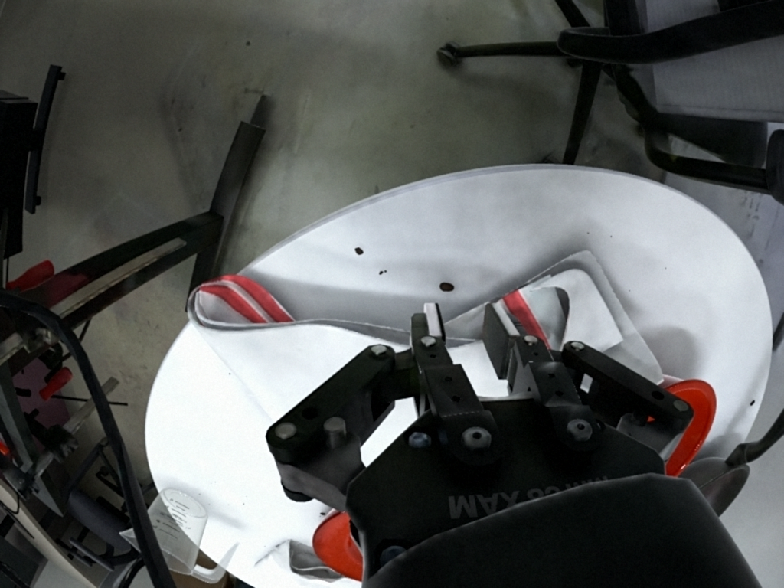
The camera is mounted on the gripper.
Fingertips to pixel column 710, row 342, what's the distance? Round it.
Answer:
29 cm
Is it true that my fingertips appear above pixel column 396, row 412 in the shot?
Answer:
yes
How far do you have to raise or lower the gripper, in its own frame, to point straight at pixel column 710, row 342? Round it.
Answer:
down: 5 cm
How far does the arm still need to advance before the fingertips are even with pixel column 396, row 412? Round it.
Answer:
1 cm
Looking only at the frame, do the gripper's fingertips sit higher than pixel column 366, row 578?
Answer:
yes
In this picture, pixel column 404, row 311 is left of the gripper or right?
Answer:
left
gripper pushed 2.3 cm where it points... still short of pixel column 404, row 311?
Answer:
yes
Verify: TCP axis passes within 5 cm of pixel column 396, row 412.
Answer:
no
